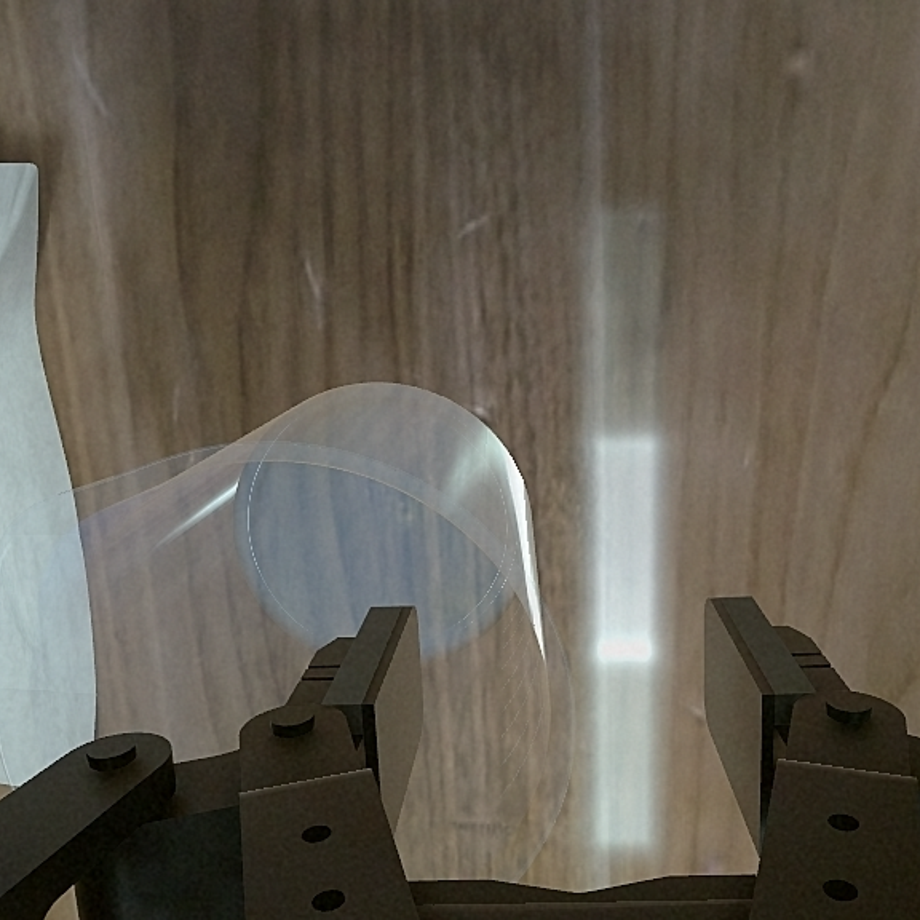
Counting only the direction the gripper points, the surface at column 358, row 131 is ahead of the jaw tips by 71 millimetres.
Relative to the end effector, the surface at column 358, row 131 falls on the left.
Aligning the TCP with the surface at column 665, row 716 requires a shift to the right.
Measured from the fingertips, the surface at column 555, row 457 is 75 millimetres away.
To aim directly at the surface at column 358, row 131, the end effector must shift, in its own camera frame, up.
In the gripper's forward direction, the gap from the tips to the surface at column 665, row 716 measures 74 millimetres.
